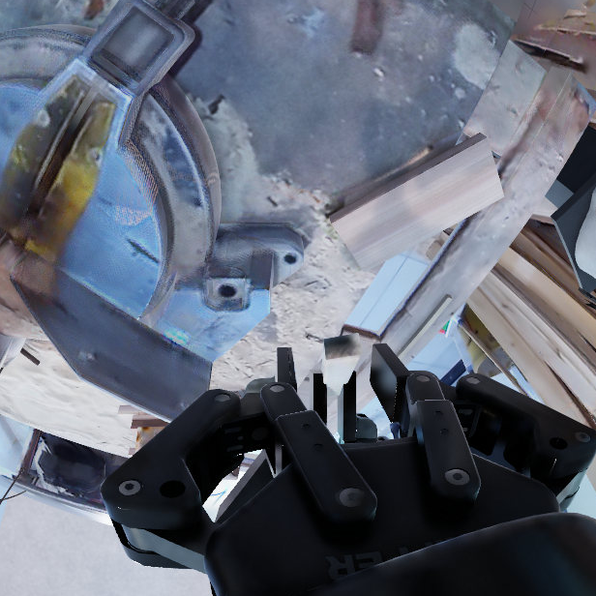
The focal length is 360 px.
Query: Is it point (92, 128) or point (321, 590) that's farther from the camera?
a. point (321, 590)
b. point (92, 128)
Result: b.
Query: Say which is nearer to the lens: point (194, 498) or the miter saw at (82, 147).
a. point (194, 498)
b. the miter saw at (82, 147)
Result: a.
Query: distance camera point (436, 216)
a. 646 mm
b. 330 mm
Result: b.
